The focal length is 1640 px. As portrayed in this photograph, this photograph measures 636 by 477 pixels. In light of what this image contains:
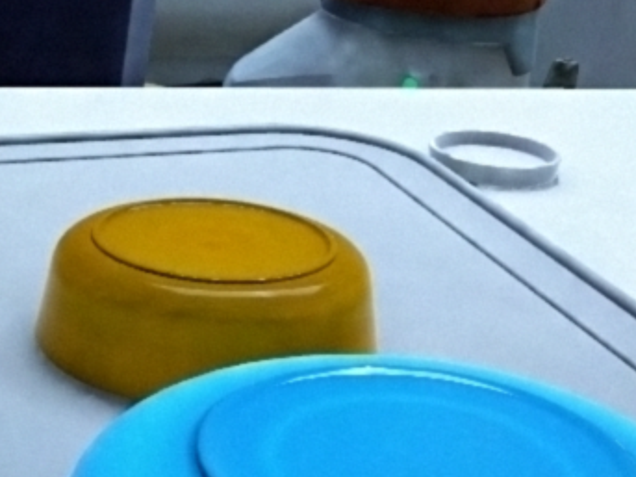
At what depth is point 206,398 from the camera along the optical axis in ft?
0.824

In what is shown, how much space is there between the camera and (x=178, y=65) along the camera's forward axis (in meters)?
1.725

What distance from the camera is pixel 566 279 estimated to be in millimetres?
435

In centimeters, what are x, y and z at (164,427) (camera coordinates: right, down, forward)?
(-2.3, 2.8, 24.1)

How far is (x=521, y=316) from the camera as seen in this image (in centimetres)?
40.6

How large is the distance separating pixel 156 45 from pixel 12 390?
139.3 centimetres

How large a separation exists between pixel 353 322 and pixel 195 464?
0.127 meters

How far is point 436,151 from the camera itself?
0.529 metres

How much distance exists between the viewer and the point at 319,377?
26.0 centimetres

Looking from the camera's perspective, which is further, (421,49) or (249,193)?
(421,49)

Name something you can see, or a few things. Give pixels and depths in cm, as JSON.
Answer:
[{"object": "round ring", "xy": [510, 169], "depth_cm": 51.8}]

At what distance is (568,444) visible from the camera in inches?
9.70

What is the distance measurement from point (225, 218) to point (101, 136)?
0.477 feet

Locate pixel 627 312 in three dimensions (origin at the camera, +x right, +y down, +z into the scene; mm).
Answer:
(78, 19, 415)

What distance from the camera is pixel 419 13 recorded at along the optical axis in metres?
0.927

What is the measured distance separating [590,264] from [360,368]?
207mm

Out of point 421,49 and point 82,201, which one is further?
point 421,49
